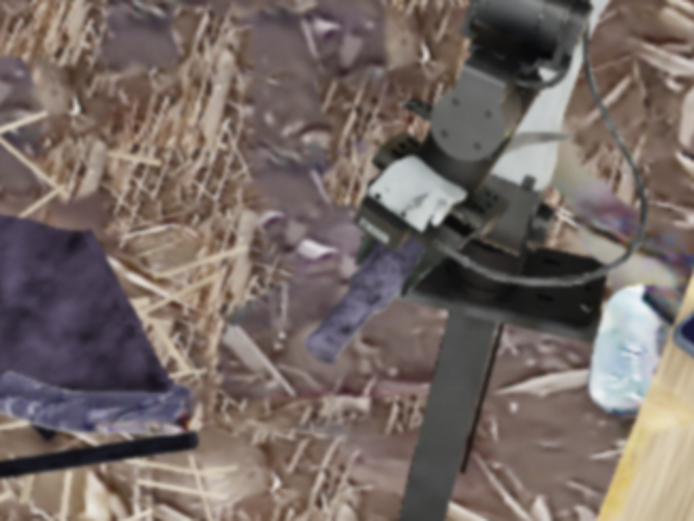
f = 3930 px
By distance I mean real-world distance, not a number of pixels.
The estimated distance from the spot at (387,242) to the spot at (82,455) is 0.43 metres.
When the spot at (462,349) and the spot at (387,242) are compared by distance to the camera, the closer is the spot at (387,242).
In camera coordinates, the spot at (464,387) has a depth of 3.48 metres.
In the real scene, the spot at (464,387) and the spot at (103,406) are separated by 0.42 metres, point to point.
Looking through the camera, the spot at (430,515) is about 3.63 metres away.
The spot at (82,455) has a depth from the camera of 3.24 metres.
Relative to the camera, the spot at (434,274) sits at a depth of 3.36 metres.
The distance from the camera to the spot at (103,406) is 3.18 metres.
